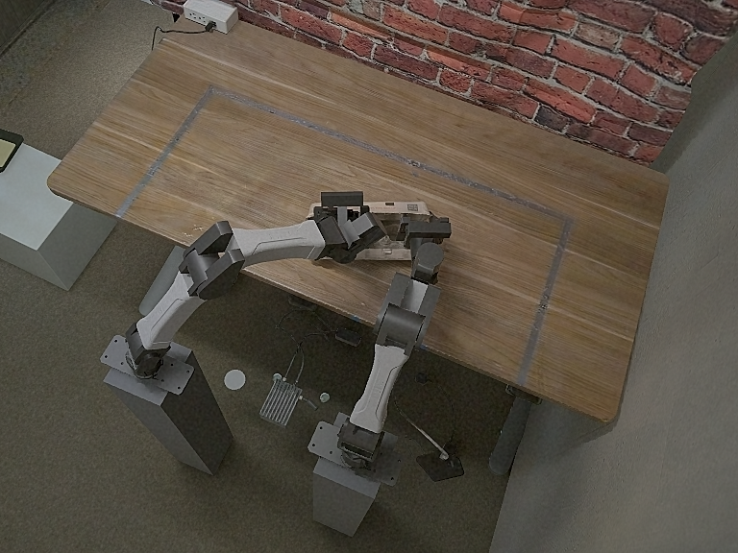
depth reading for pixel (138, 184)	1.7 meters
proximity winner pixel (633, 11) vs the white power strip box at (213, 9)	pixel (633, 11)
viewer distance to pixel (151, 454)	2.2 meters
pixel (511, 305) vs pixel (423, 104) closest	pixel (511, 305)
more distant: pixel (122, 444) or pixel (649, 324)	pixel (122, 444)
